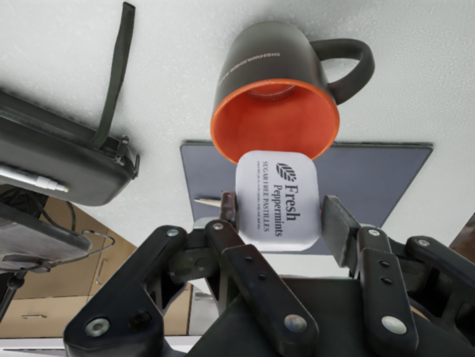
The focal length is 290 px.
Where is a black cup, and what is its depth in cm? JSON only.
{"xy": [281, 110], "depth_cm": 26.6}
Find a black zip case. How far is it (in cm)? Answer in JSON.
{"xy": [63, 157], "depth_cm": 28.8}
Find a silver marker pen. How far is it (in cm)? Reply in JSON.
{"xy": [38, 180], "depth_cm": 30.3}
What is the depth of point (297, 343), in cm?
6.8
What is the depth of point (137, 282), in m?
0.09
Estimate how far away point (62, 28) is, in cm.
23.4
